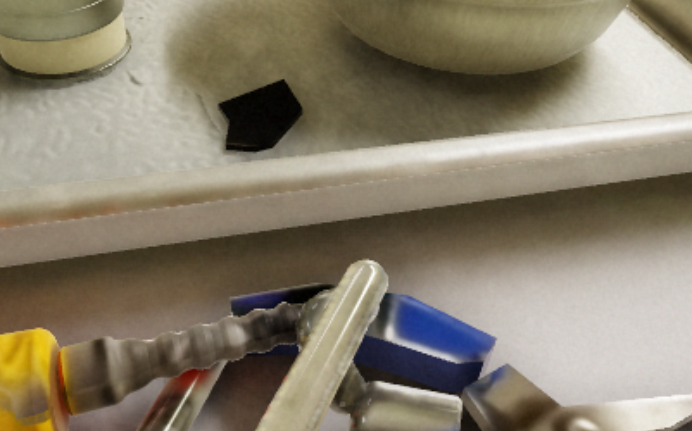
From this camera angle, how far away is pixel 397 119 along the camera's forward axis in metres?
0.19

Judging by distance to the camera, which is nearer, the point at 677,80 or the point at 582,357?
the point at 582,357

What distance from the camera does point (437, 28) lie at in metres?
0.18

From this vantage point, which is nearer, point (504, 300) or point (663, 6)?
point (504, 300)

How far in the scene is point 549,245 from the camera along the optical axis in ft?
0.53

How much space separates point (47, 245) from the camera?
0.463ft

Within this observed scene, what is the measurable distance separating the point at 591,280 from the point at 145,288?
0.332 feet

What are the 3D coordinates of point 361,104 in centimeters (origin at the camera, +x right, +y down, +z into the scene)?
(0.5, -3.3, 19.6)

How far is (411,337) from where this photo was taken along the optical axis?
129mm

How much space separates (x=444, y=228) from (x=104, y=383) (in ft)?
0.28

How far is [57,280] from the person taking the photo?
0.486 feet

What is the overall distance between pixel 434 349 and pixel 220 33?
0.14m

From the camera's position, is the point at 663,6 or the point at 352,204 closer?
the point at 352,204

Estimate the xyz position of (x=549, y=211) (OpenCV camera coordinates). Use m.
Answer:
(0.052, -0.001, 0.171)

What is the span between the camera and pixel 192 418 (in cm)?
12.1

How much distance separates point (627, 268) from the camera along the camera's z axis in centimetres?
15.8

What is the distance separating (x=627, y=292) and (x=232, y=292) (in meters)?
0.09
